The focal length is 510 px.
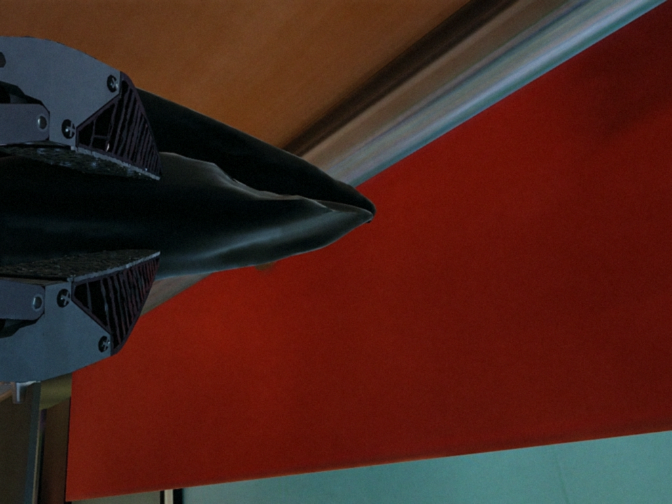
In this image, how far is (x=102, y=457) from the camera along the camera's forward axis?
985 mm

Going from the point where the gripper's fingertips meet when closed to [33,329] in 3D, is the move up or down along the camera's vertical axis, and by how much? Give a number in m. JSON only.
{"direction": "down", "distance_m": 0.032}

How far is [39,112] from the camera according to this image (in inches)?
4.48

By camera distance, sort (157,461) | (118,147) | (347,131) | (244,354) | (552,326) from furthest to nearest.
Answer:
(157,461)
(244,354)
(347,131)
(552,326)
(118,147)

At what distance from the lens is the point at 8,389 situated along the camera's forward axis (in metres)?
1.563

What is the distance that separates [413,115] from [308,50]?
12.7 centimetres

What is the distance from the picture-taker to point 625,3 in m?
0.426

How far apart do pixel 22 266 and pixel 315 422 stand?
493 millimetres

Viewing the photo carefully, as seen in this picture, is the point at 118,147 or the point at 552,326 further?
the point at 552,326

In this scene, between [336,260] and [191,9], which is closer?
[191,9]

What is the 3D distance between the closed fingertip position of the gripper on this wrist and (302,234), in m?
0.087

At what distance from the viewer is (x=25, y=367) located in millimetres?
115

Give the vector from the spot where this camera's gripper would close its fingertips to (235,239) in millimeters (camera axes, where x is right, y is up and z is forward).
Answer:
(29, -9, 19)

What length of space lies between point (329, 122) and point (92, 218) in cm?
46.0

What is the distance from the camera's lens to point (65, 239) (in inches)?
7.09

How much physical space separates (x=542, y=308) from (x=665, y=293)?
90mm

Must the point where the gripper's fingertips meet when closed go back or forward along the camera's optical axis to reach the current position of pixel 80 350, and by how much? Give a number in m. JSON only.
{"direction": "back", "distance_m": 0.062}

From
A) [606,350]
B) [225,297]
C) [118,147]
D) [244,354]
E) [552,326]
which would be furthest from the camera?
[225,297]

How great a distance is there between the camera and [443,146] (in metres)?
0.524

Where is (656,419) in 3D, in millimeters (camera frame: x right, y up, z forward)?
(224, -117, 355)

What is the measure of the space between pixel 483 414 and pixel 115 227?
1.218 feet

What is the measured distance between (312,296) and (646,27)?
426mm

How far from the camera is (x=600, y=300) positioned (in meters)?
0.393

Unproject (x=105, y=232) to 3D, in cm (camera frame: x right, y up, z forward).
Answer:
(-8.2, 0.7, 18.1)

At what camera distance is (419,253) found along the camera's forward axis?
1.721ft

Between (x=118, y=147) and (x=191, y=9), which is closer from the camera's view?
(x=118, y=147)

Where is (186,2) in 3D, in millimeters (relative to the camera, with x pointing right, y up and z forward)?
(-126, 211, 430)
